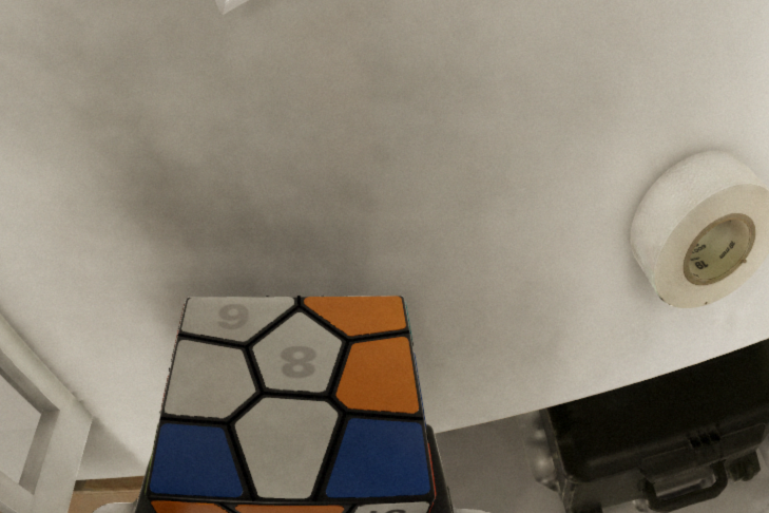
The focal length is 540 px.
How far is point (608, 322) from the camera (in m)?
0.197
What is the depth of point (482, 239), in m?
0.169
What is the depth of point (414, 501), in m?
0.097
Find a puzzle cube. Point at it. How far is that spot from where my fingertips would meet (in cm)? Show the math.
Where the fingertips would meet: pixel (297, 435), depth ≈ 14.1 cm
Puzzle cube: pixel (243, 432), depth ≈ 10.8 cm
Forward = object depth − fingertip depth = 10.8 − 14.1 = -3.3 cm
Right of the fingertips ≈ -1.0 cm
Down from the fingertips ≈ -1.1 cm
Total distance = √(forward² + right² + down²) = √((-3.3)² + (-1.0)² + (-1.1)²) = 3.6 cm
